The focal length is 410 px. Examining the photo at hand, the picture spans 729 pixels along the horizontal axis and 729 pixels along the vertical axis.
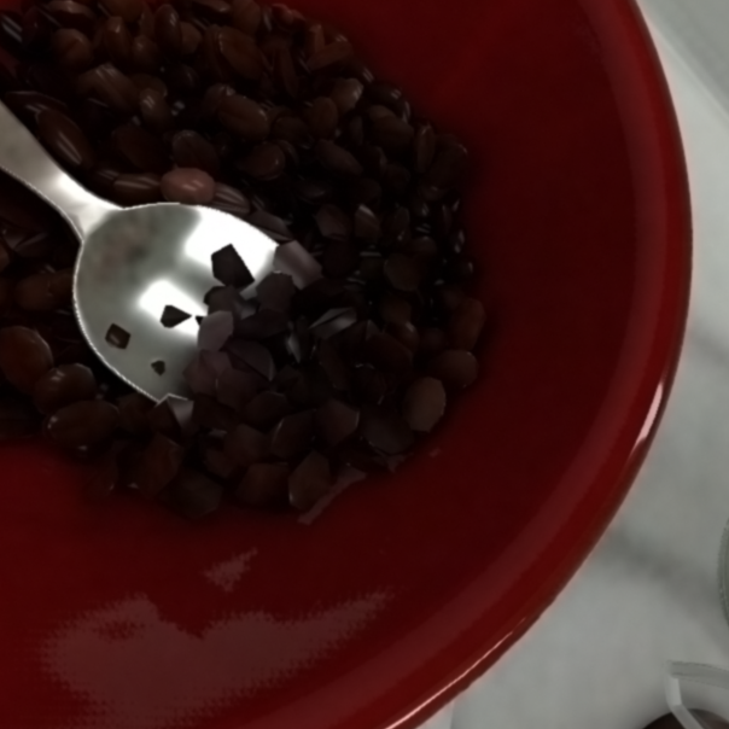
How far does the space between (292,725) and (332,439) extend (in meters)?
0.041

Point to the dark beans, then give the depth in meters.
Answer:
(57, 386), 0.077 meters

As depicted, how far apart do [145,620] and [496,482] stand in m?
0.050

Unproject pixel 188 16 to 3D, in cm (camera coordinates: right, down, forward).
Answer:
(-3.8, -8.1, 10.2)

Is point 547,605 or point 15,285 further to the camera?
point 15,285

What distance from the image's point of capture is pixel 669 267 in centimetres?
5.7

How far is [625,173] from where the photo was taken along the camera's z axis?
0.065m

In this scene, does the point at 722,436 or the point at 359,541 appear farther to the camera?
the point at 722,436

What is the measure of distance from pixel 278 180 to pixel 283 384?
48 millimetres

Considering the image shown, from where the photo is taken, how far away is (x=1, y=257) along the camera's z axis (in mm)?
87

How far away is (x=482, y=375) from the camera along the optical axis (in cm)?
8.1

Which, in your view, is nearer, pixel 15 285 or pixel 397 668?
pixel 397 668

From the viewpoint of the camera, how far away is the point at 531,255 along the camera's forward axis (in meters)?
0.082

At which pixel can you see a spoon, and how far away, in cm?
(139, 283), 8.9 cm

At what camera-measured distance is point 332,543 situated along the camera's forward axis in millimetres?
67

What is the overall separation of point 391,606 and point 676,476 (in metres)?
0.121

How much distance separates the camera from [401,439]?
78 mm

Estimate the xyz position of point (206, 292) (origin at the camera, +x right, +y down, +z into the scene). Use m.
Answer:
(-0.031, -0.016, 0.094)

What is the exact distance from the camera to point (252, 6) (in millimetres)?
100
